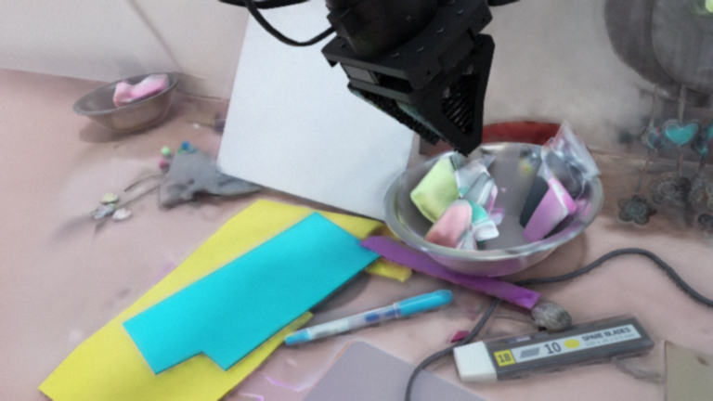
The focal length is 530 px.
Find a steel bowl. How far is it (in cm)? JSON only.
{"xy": [125, 116], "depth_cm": 79.0}
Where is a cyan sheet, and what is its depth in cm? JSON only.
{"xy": [207, 320], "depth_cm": 42.0}
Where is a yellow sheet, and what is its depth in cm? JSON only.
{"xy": [109, 355], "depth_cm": 40.9}
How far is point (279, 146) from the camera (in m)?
0.567
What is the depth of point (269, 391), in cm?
35.9
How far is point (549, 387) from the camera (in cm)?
32.5
